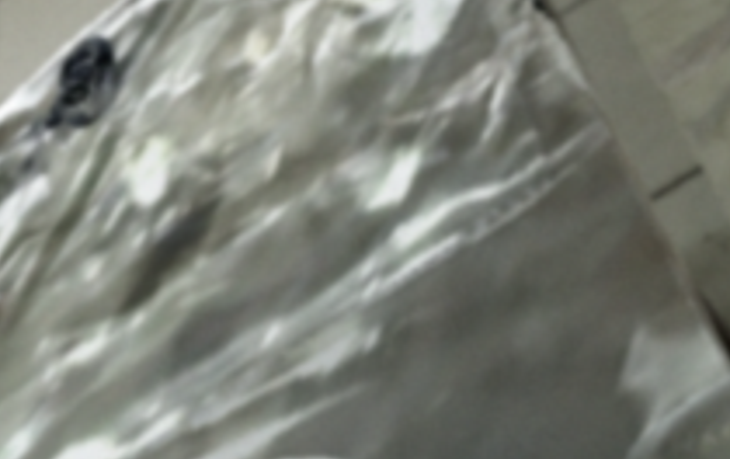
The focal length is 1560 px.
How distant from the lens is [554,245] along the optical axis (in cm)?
88.2

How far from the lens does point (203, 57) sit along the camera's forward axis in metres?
1.219

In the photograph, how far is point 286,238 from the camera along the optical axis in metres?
1.028

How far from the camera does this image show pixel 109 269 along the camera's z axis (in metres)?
1.138

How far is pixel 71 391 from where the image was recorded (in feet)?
3.522

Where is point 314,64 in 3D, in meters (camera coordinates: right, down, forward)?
(-0.036, -0.118, 1.119)

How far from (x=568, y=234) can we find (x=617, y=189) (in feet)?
0.120

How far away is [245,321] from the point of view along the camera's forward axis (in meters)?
1.001

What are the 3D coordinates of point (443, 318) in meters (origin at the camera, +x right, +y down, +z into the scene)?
(0.045, 0.051, 0.902)

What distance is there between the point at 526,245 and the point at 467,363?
0.258ft

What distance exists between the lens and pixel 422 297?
0.923m

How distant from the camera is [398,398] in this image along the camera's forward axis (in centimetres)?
88.6

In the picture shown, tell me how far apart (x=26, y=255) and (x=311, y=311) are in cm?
34.2

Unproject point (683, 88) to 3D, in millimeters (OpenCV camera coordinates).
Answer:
(186, -83, 931)

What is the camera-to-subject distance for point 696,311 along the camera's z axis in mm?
795
